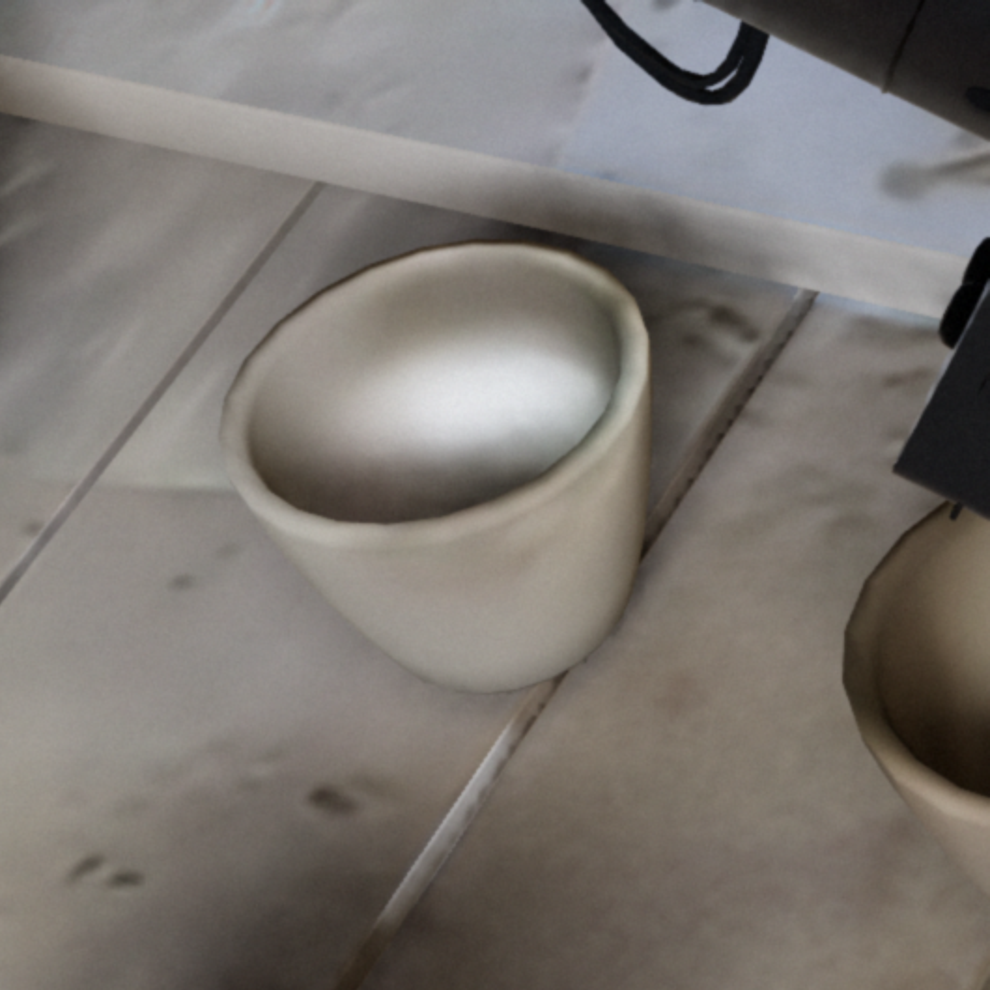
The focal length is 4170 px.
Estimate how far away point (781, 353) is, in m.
0.560
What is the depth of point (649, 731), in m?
0.516
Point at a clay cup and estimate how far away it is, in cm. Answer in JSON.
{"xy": [439, 454], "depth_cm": 54.2}
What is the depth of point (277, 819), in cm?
52.3
